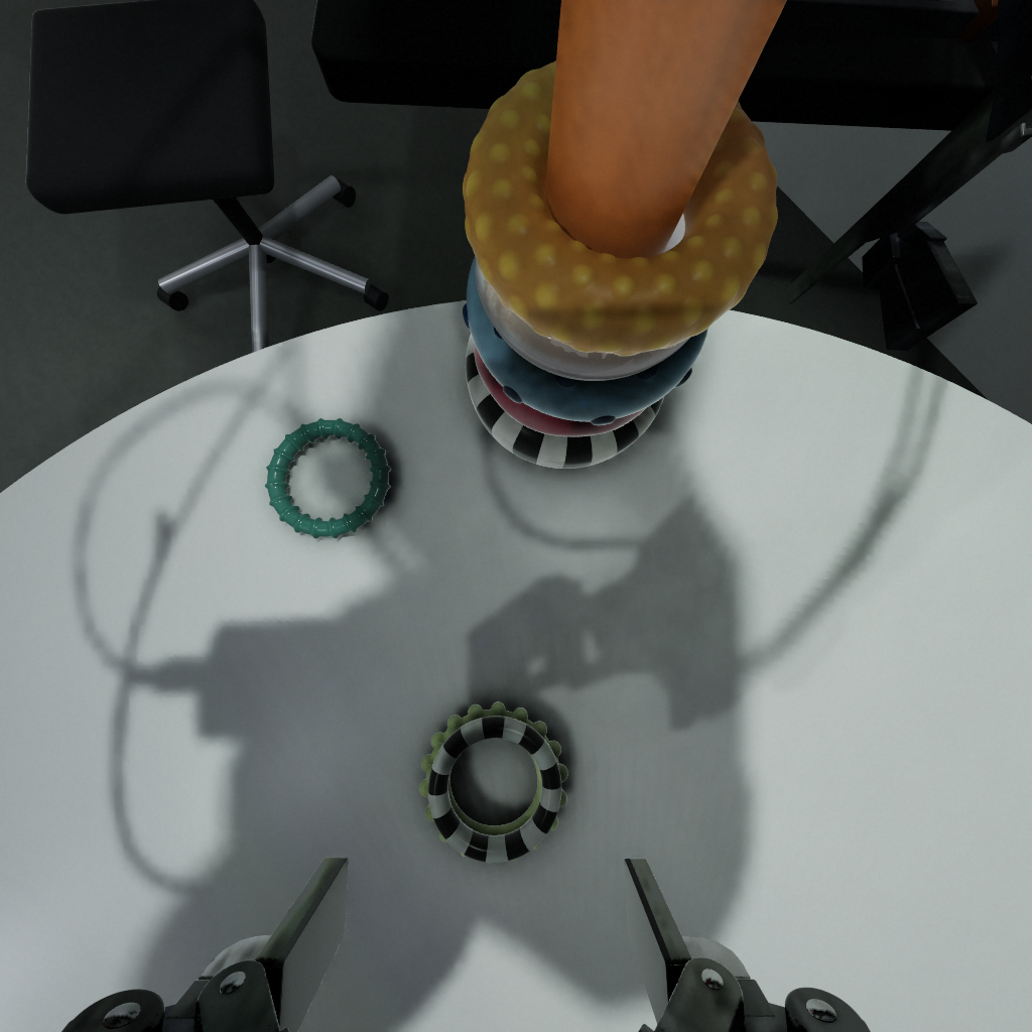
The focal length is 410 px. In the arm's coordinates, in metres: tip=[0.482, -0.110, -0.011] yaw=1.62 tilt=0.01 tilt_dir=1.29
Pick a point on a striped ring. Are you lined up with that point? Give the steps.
Striped ring: at (515, 842)
Spot straight below the gripper: (496, 780)
Offset right in the picture ≈ 0.008 m
Offset up in the picture ≈ -0.016 m
Picture right, in the arm's axes = (cos(yaw), sin(yaw)) = (cos(1.62), sin(1.62)) = (-0.049, 0.999)
Picture up, in the arm's axes = (-sin(yaw), cos(yaw)) = (-0.999, -0.049)
Move = offset right * picture right + offset up * picture up = 0.008 * (-0.049, 0.999) + (-0.016) * (-0.999, -0.049) = (0.016, 0.009) m
New position = tip + move = (0.482, -0.110) + (0.016, 0.009) = (0.498, -0.101) m
Length of the move = sqrt(0.016^2 + 0.009^2) = 0.018 m
Lined up (within 0.02 m)? 0.018 < 0.02, so yes
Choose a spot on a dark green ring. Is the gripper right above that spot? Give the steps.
Dark green ring: at (281, 463)
Spot straight below the gripper: (496, 780)
Offset right in the picture ≈ -0.110 m
Offset up in the picture ≈ 0.155 m
Picture right, in the arm's axes = (cos(yaw), sin(yaw)) = (cos(1.62), sin(1.62)) = (-0.049, 0.999)
Picture up, in the arm's axes = (-sin(yaw), cos(yaw)) = (-0.999, -0.049)
Move = offset right * picture right + offset up * picture up = -0.110 * (-0.049, 0.999) + 0.155 * (-0.999, -0.049) = (-0.149, -0.117) m
New position = tip + move = (0.482, -0.110) + (-0.149, -0.117) = (0.333, -0.227) m
Length of the move = sqrt((-0.149)^2 + (-0.117)^2) = 0.189 m
Lined up (within 0.02 m)? 0.189 >= 0.02, so no
